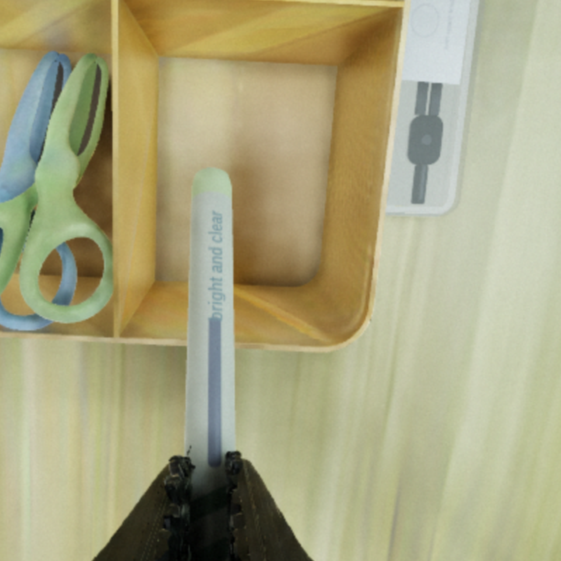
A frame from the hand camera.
Is the green scissors seen at (65, 125) on the gripper's line, within 5 centimeters? Reply YES or NO. NO.
By how much should the gripper move forward to bring its tips level with the green scissors seen at (65, 125)? 12.0 centimeters.
